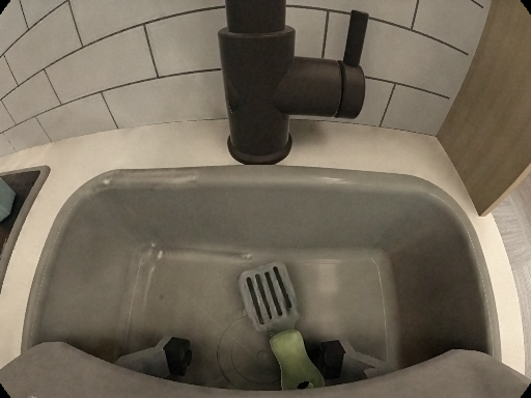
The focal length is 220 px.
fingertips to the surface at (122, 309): 9.4 centimeters left, 1.1 centimeters up, 1.4 centimeters forward
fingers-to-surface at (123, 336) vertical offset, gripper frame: 0.8 centimeters down
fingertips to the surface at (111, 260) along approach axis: 1.3 centimeters
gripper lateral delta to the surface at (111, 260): 9.9 centimeters left
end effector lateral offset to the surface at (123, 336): 9.2 centimeters left
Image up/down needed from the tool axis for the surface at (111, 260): up
